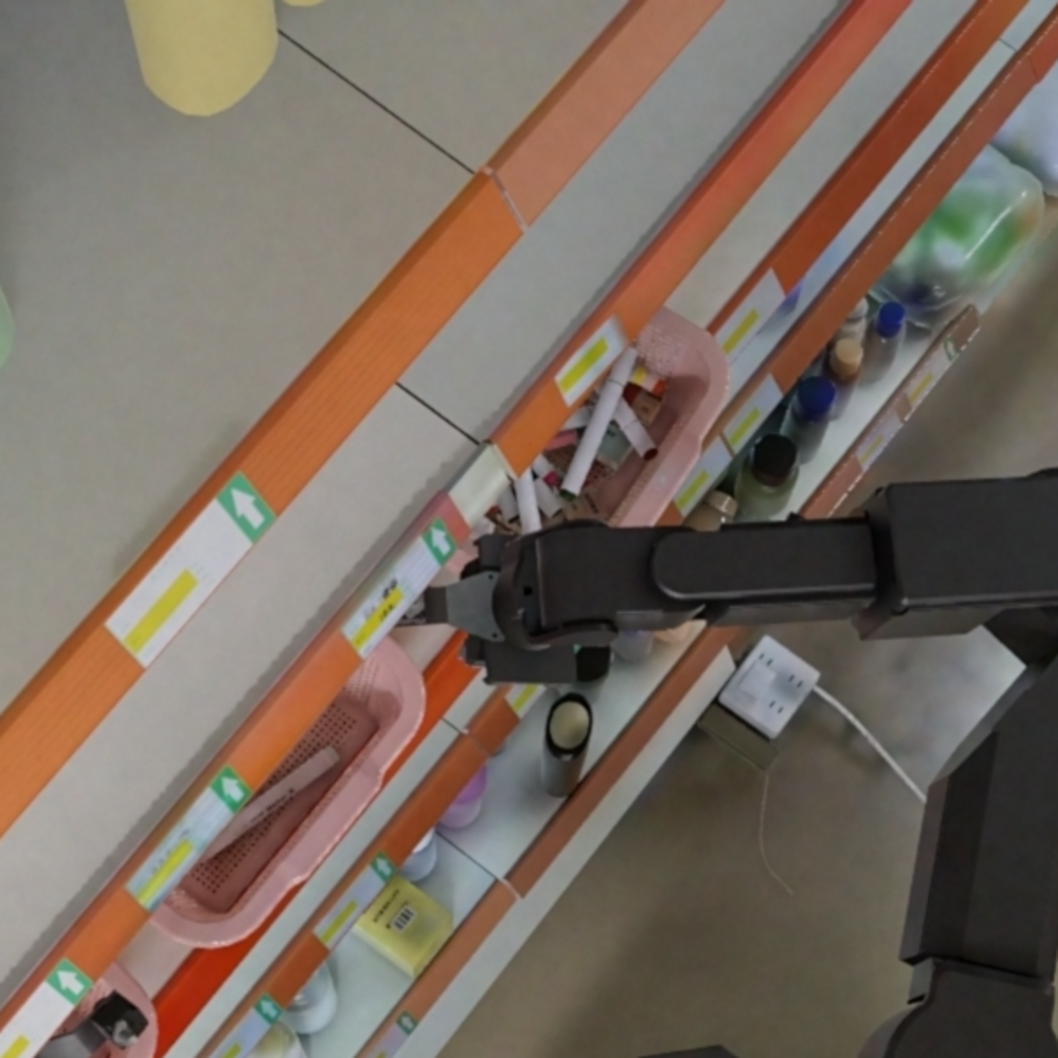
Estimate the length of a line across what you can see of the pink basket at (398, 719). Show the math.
Actual span ≈ 25.6 cm
Opposite edges: (189, 945), (419, 669)
Span in the image = sqrt((419 - 189)^2 + (945 - 669)^2) = 359 px
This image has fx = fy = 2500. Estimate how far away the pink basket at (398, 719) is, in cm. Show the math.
Distance from the camera = focal length * actual span / span in the image = 2500 * 25.6 / 359 = 178.3 cm
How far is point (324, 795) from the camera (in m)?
1.864
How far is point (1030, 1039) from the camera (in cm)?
154.7
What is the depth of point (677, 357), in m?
1.913
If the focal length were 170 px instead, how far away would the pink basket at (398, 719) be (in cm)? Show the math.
Distance from the camera = focal length * actual span / span in the image = 170 * 25.6 / 359 = 12.1 cm
